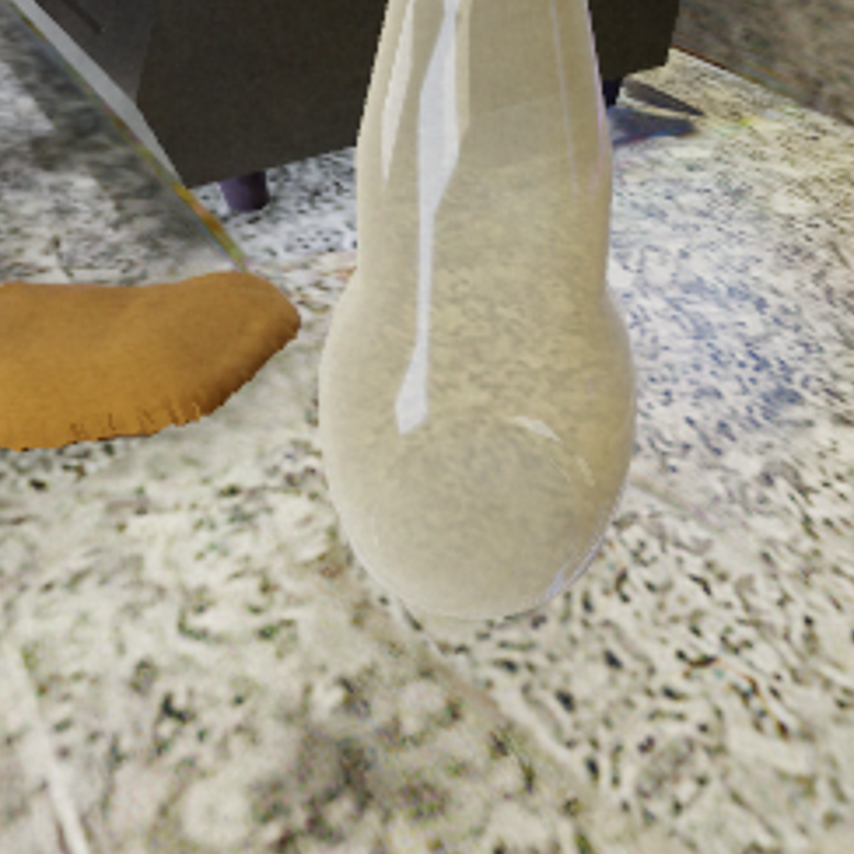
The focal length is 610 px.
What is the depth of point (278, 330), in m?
0.258
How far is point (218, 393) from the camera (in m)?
0.237
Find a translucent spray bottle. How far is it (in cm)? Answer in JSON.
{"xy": [467, 271], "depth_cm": 11.5}
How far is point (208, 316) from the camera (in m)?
0.243
